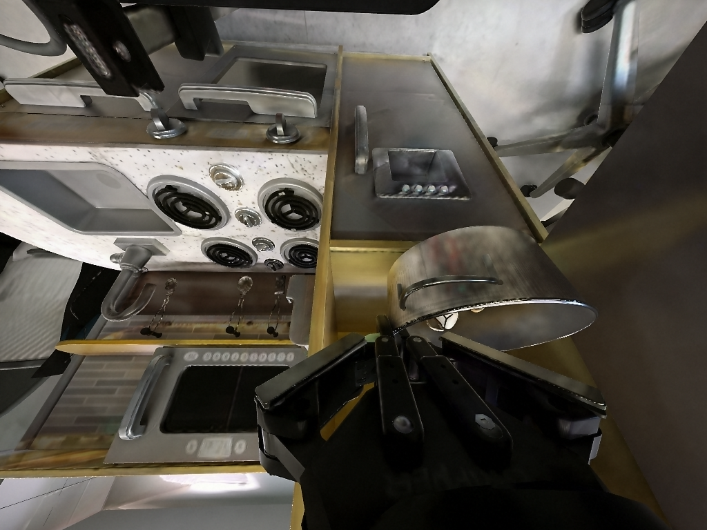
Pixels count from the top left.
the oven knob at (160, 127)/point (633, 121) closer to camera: Point (633, 121).
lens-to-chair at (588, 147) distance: 0.739 m.
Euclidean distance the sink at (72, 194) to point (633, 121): 0.867 m.
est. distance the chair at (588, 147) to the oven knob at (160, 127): 1.229 m.
